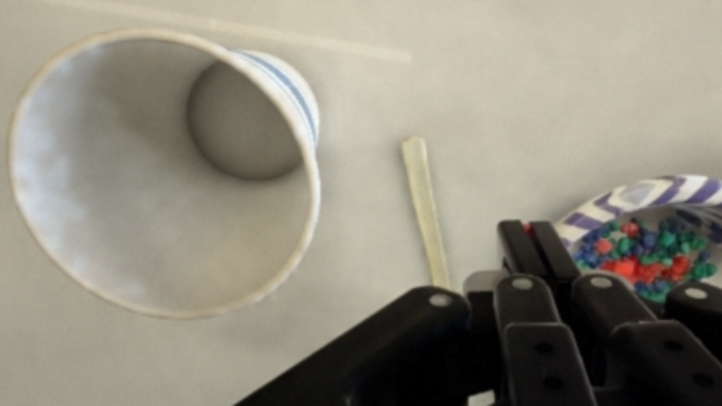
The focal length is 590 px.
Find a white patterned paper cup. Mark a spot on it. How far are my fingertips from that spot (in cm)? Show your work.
Where the fingertips would meet: pixel (520, 252), depth ≈ 17.2 cm
White patterned paper cup: pixel (182, 213), depth ≈ 23.6 cm
Ahead = object depth − fingertip depth = 23.6 − 17.2 = 6.4 cm
Right of the fingertips ≈ -12.6 cm
Down from the fingertips ≈ -1.2 cm
Total distance = √(ahead² + right² + down²) = √(6.4² + (-12.6)² + (-1.2)²) = 14.2 cm
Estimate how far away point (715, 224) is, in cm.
29.7
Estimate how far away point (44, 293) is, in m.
0.303
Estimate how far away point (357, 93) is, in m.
0.278
